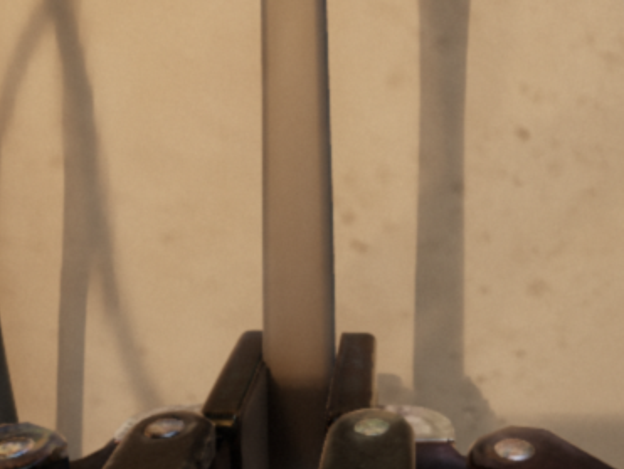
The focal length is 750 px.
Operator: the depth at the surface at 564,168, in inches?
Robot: 7.6 in
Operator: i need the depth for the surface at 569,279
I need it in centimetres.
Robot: 19.8 cm
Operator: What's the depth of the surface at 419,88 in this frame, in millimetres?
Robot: 193 mm
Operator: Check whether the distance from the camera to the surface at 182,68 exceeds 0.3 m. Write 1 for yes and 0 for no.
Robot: 0
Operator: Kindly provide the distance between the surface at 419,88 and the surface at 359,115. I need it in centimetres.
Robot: 1.7 cm
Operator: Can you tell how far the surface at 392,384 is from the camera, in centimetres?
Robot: 21.1 cm
